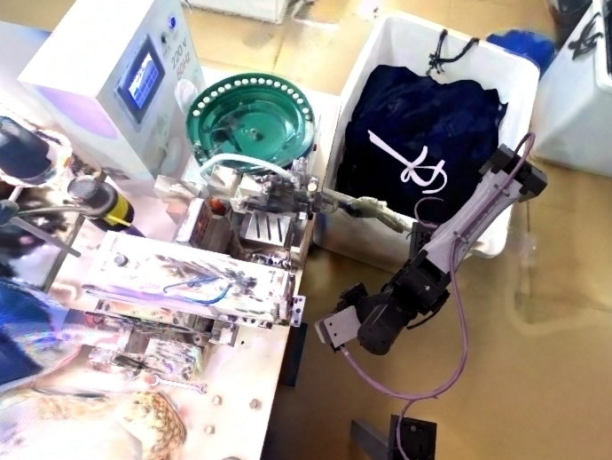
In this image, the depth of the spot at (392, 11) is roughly 1492 mm.
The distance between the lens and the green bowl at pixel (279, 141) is 894 mm.
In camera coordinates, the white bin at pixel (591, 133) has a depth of 1662 mm.
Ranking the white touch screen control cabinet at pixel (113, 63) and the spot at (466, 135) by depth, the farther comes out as the spot at (466, 135).
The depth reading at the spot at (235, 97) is 915 mm.
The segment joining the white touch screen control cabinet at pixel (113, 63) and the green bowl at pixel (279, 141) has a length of 358 mm.
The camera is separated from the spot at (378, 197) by 1357 mm.
